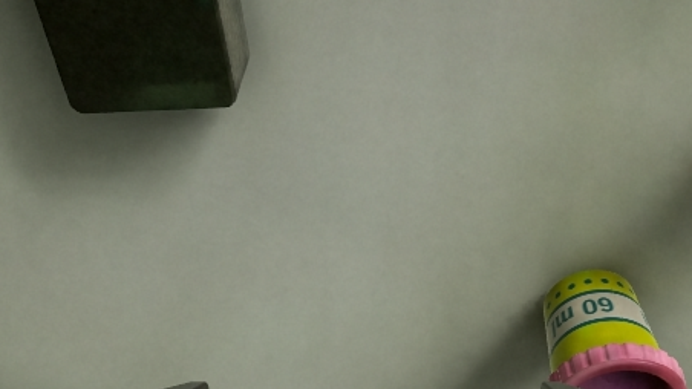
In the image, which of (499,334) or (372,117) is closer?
(372,117)

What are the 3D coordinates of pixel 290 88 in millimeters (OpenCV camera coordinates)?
(-18, -36, 268)

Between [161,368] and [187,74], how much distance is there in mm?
168

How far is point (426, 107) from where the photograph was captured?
269mm

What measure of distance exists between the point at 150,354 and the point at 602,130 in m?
0.212

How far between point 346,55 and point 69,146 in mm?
105

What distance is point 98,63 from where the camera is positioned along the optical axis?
232mm

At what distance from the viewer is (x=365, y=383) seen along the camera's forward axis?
0.353m

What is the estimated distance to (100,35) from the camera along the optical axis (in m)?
0.227

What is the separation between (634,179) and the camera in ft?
0.924

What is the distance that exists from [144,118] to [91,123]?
0.062 feet

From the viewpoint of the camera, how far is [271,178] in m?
0.290

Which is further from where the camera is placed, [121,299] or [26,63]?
[121,299]

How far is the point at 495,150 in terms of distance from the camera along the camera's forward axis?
0.278m

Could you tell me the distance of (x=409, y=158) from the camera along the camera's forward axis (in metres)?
0.282

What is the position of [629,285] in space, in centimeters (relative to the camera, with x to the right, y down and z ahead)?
(11.4, 3.7, 30.8)

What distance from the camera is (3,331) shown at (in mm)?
344

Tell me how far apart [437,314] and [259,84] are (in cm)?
12.4

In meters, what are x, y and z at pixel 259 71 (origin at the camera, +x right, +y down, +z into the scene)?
(-0.028, -0.041, 0.265)

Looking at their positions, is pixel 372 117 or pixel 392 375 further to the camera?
pixel 392 375

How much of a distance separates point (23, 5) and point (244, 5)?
0.069 metres
